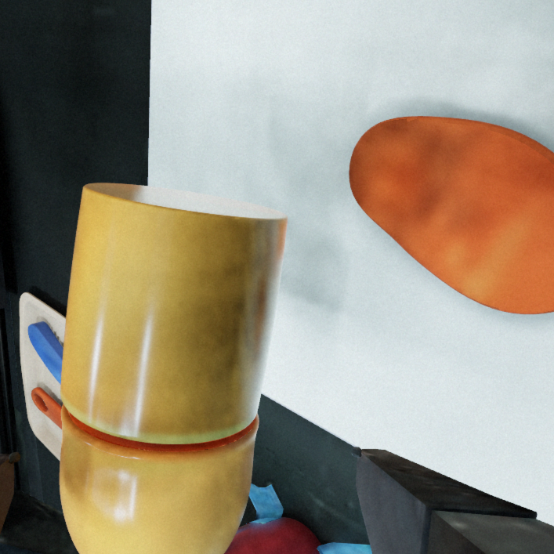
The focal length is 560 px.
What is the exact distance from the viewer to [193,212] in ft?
0.27

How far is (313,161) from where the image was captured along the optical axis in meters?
0.24

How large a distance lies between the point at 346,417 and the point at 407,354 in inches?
1.86

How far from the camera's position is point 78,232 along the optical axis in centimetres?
9.0

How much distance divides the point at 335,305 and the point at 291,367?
0.04 metres

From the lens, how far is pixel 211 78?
0.27m

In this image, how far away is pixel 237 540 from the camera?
27.4 centimetres

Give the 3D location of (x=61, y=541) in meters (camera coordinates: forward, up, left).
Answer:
(0.136, -0.070, 0.057)

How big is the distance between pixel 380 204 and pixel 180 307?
0.14m

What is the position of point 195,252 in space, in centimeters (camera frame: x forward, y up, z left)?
(8.3, 0.3, 1.2)

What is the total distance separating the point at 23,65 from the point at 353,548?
37.3 centimetres

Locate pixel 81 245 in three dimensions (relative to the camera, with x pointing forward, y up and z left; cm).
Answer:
(8.8, 0.5, 3.2)

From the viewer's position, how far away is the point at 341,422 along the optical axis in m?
0.26

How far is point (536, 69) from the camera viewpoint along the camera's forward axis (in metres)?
0.18

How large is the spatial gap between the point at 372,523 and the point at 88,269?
63mm

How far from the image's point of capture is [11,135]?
0.42 meters

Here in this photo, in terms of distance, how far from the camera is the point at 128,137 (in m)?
0.33
